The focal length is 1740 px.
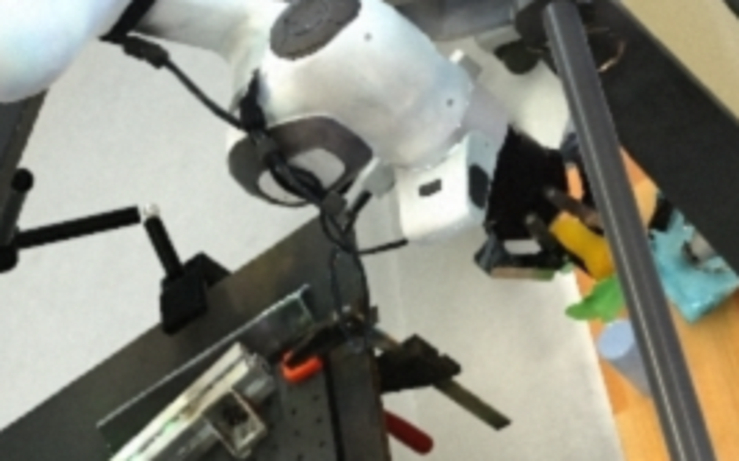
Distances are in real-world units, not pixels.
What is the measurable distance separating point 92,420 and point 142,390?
7.0 centimetres

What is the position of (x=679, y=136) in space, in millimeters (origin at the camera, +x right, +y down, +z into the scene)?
(199, -60, 1124)

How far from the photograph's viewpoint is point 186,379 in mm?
1642

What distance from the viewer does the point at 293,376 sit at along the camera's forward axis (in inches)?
60.64

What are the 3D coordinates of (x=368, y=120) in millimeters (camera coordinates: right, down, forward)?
(-1, -78, 1236)

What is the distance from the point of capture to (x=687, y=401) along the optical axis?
821 millimetres

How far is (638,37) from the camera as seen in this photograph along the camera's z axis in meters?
1.06

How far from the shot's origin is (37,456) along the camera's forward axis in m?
1.77

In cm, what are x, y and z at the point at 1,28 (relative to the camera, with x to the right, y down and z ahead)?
(-24.9, -13.6, 117.3)

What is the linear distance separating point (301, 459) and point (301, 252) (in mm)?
241

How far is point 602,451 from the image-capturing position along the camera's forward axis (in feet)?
7.40

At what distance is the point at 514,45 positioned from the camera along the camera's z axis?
8.836 ft

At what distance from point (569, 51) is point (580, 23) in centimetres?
3.0

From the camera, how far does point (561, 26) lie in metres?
1.01

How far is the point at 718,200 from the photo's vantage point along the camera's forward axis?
1172 mm
